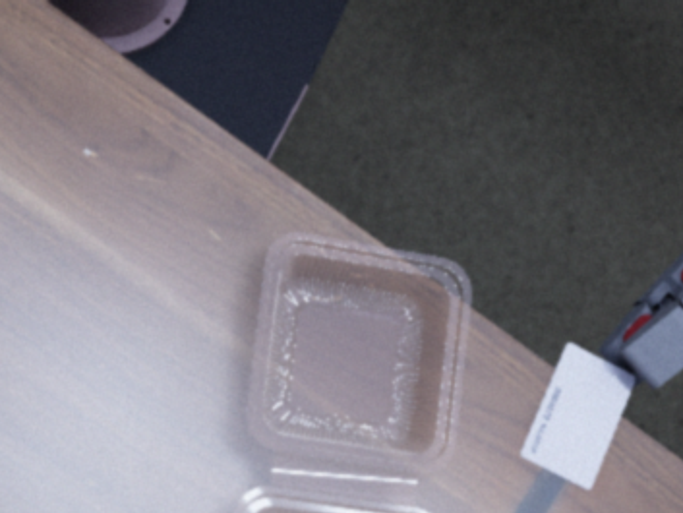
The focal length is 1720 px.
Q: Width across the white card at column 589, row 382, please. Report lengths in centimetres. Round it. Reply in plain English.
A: The white card at column 589, row 382 has a width of 5 cm.
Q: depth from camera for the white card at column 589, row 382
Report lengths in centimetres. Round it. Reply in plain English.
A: The white card at column 589, row 382 sits 115 cm from the camera.
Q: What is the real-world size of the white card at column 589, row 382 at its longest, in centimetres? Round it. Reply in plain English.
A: Tip to tip, the white card at column 589, row 382 measures about 9 cm.
